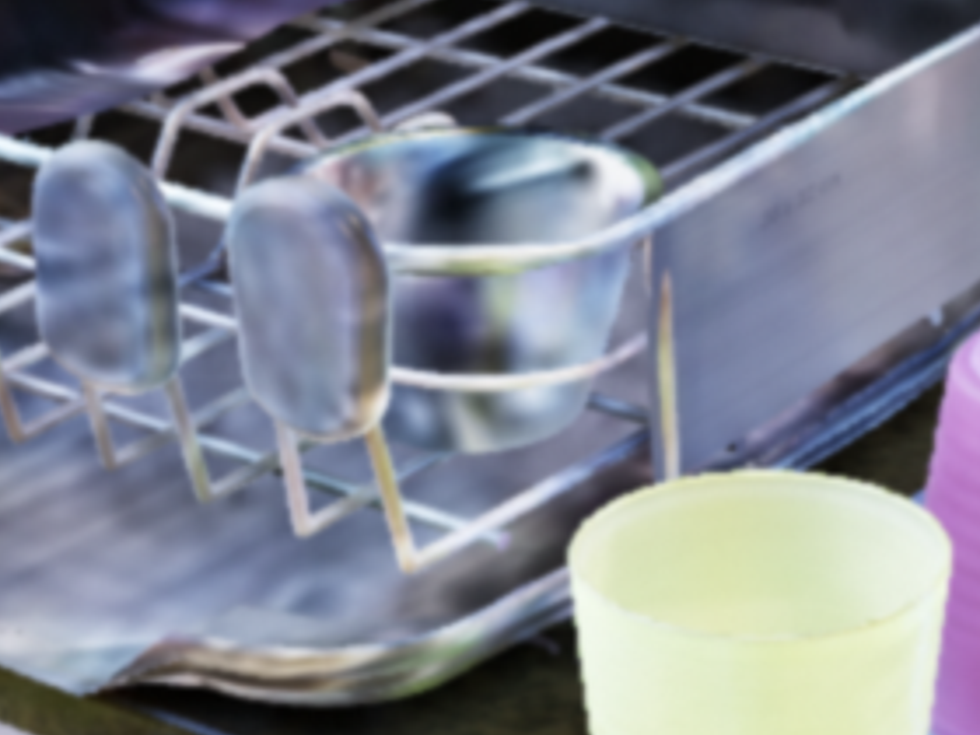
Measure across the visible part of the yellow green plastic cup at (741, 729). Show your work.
True span ≈ 6.6 cm
Edges: (591, 729), (926, 729)
Span in the image = 926 − 591 = 335 px
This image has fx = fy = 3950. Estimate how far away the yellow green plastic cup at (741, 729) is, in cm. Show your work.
Depth = focal length × true span ÷ span in the image = 3950 × 6.6 ÷ 335 = 77.8 cm
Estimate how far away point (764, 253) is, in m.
0.92
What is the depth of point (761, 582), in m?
0.83
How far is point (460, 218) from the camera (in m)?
0.97
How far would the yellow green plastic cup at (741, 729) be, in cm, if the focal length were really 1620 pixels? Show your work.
Depth = focal length × true span ÷ span in the image = 1620 × 6.6 ÷ 335 = 31.9 cm
